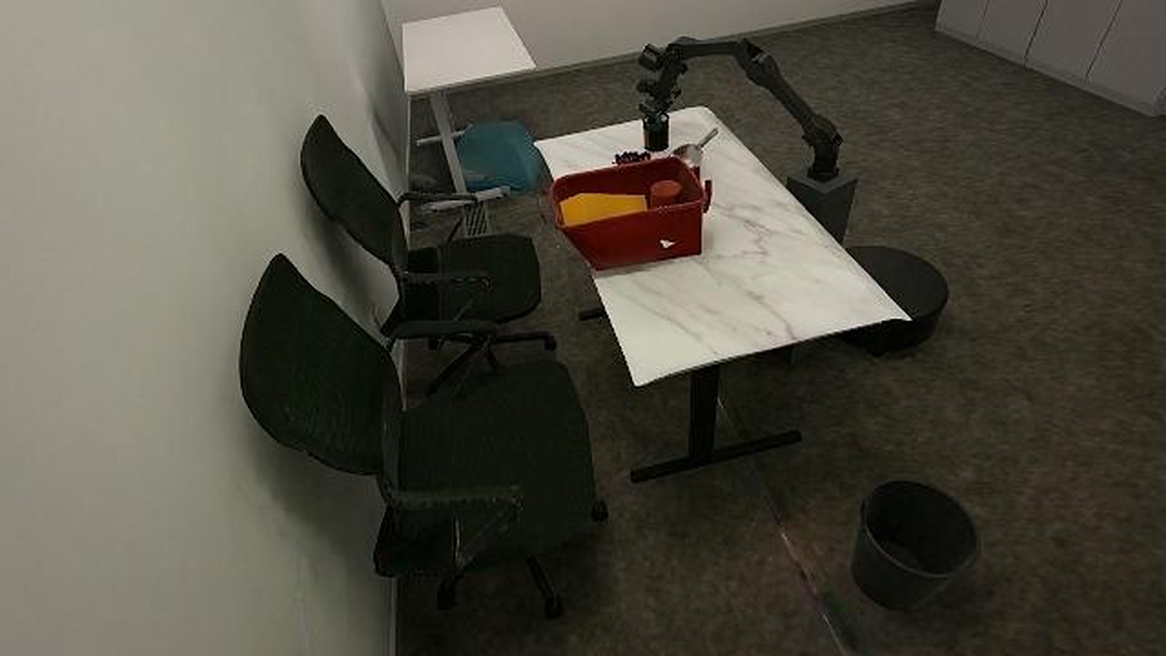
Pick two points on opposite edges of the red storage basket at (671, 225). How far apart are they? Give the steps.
Real span ≈ 39.2 cm
Opposite edges: (556, 226), (710, 201)
Span in the image = √((710 - 556)² + (226 - 201)²) = 156 px
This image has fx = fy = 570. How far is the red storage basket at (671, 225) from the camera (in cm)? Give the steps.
Depth = focal length · real span / span in the image = 570 · 39.2 / 156 = 143.2 cm
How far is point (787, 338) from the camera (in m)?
1.228
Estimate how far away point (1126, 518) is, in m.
1.583
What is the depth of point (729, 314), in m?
1.301
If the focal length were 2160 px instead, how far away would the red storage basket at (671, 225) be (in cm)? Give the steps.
Depth = focal length · real span / span in the image = 2160 · 39.2 / 156 = 542.8 cm
